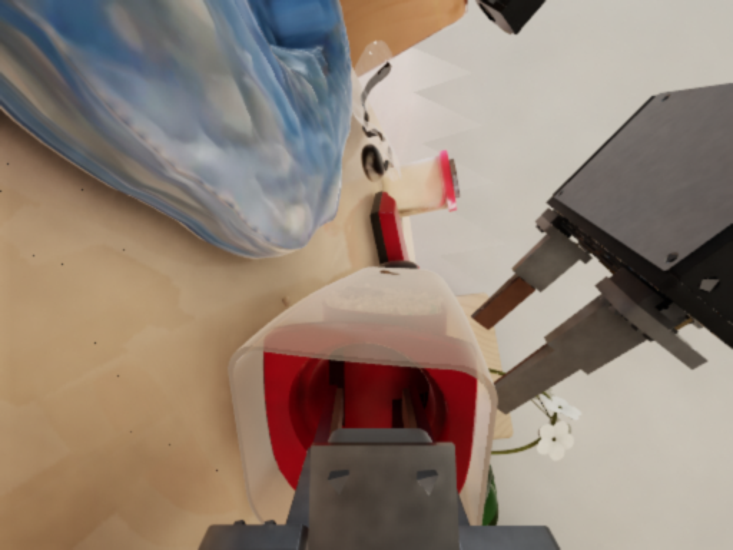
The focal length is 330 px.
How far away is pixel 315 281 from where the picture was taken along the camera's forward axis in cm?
26.0

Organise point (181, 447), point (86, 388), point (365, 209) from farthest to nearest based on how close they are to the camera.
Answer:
point (365, 209), point (181, 447), point (86, 388)

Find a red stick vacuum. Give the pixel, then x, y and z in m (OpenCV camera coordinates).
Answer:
(328, 324), at (-0.016, 0.021, 0.140)

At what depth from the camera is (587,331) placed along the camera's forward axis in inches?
5.78

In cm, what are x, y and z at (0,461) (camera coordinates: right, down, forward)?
(-9.0, 4.6, 8.0)

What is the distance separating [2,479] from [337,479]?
3.45 inches

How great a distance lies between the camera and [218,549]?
7.8 centimetres

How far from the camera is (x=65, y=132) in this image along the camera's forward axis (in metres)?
0.091

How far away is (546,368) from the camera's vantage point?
16.1 cm

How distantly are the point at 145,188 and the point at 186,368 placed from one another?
0.072m

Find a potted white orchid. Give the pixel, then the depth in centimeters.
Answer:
(559, 431), 54.9 centimeters

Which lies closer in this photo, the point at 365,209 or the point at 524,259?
the point at 524,259

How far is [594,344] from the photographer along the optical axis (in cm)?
14.9

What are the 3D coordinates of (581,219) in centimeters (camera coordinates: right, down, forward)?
(11.8, -3.0, 17.9)

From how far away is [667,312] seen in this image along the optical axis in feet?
0.376

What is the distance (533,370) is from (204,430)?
15.5 centimetres

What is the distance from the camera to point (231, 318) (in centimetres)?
16.3

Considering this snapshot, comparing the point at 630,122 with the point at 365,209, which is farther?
the point at 365,209

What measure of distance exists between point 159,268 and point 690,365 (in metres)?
0.209

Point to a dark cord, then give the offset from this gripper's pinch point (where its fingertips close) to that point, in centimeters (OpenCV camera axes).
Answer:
(381, 59), offset (1.9, -38.6, 32.3)
